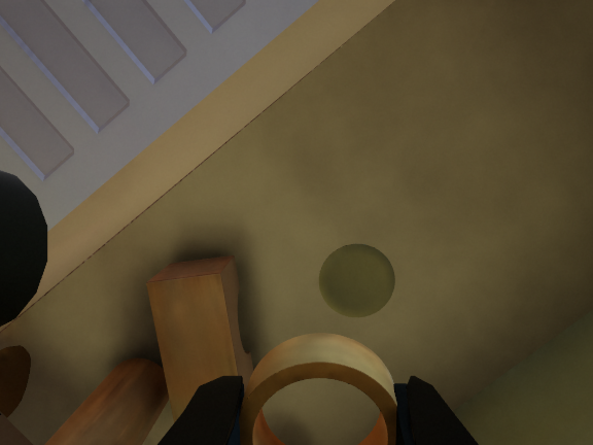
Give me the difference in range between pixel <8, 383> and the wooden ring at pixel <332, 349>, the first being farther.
I'd say 11.6 centimetres.
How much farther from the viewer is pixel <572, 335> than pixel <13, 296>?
Around 16.9 centimetres, I think.
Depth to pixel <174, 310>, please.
19.1 centimetres or so.
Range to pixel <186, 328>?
That's 19.2 centimetres.
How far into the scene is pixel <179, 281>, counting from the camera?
About 18.9 centimetres.
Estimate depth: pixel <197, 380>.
19.6 centimetres.
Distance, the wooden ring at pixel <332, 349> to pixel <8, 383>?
approx 18.7 centimetres
